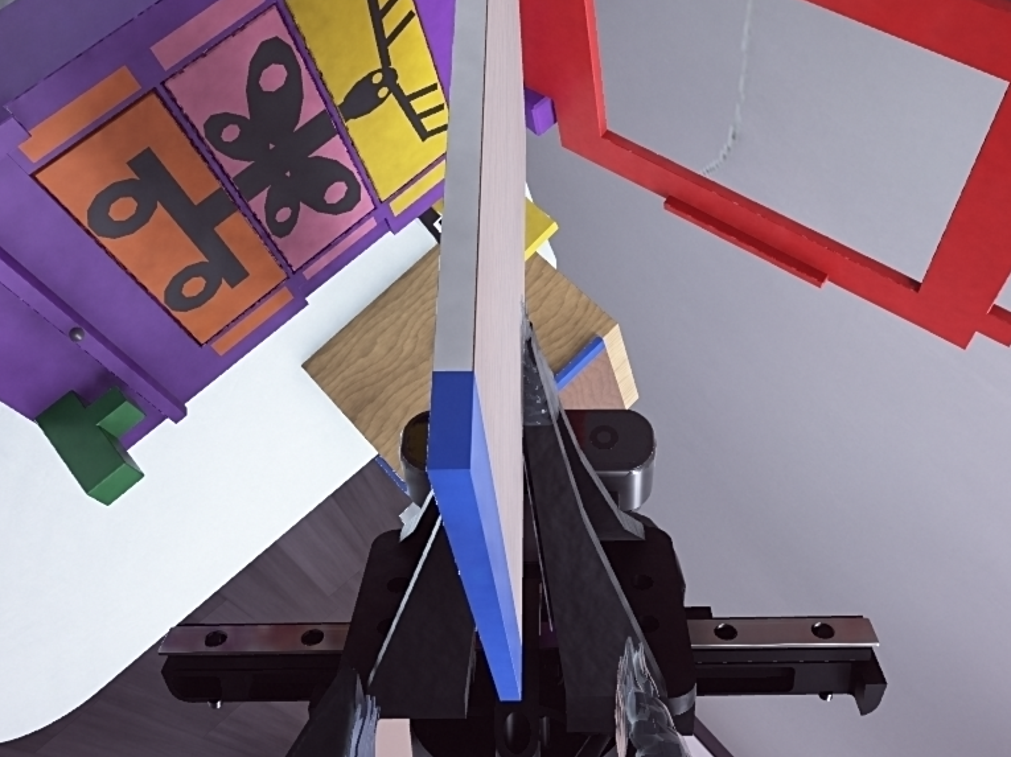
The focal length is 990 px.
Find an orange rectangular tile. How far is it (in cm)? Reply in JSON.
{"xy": [183, 247], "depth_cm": 28.0}
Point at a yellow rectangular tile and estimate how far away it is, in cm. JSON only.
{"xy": [372, 33], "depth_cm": 27.8}
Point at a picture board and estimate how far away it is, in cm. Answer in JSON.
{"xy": [477, 161], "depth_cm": 10.6}
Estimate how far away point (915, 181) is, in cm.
84.9
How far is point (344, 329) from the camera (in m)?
0.58
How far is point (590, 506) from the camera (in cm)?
23.8
